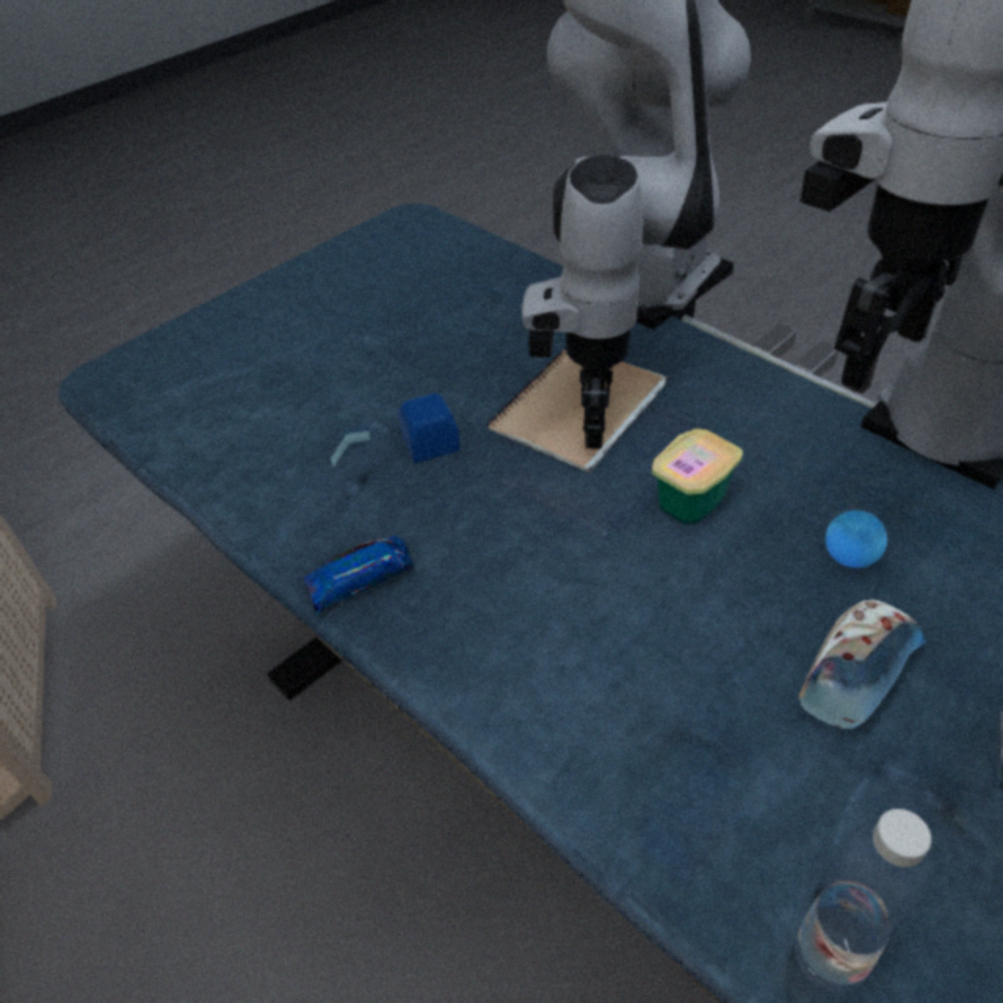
1. Jaw opening for the package @ [854, 674]? No need to be exact. Tell me briefly.
Probably around 7 centimeters.
2. Any idea how wide the blue snack packet @ [364, 571] is? No need to be exact. Answer in a sentence.
It measures about 5 centimeters.
3. Quick question, how long is the package @ [854, 674]? No need to be exact. Tell me briefly.
Maybe 14 centimeters.
4. What's the physical length of the blue snack packet @ [364, 571]? No need to be exact. Answer in a sentence.
It's about 12 centimeters long.
5. How far back from the lens is the package @ [854, 674]? No need to be exact. Tell me briefly.
Looks like 81 centimeters.
